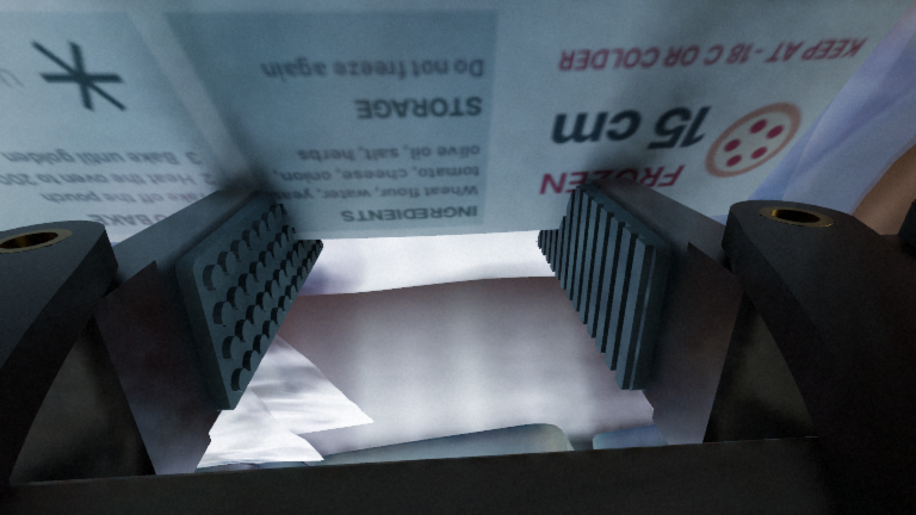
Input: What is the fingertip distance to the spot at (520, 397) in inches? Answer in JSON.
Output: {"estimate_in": 7.1}
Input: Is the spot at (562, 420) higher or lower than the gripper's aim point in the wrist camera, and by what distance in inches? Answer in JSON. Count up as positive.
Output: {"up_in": -7.4}
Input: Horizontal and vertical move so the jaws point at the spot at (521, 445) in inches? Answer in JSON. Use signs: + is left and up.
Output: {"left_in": -2.1, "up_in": -7.7}
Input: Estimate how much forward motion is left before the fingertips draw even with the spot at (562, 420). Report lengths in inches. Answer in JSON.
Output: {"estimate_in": 4.6}
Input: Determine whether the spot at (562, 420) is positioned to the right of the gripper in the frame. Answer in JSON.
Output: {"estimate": true}
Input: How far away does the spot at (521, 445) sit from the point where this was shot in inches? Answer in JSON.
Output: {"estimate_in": 11.5}
